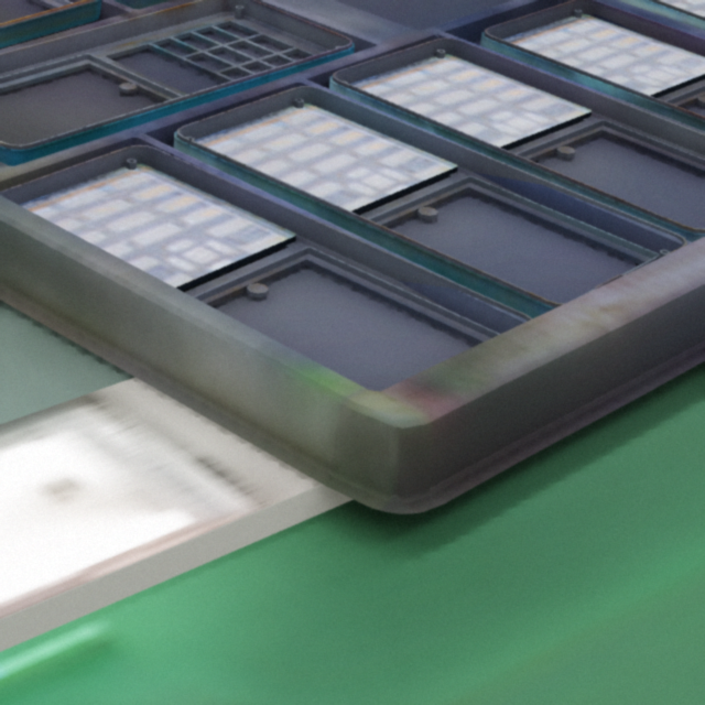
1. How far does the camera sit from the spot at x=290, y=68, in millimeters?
565 mm
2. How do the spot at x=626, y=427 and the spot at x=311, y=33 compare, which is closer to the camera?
The spot at x=626, y=427
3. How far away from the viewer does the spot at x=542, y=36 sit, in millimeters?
615 mm
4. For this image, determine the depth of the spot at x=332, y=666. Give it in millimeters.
356 mm
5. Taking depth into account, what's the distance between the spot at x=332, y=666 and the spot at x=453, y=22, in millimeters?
300 mm
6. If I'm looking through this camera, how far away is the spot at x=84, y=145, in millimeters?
507 mm
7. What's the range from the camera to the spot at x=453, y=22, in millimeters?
608 mm
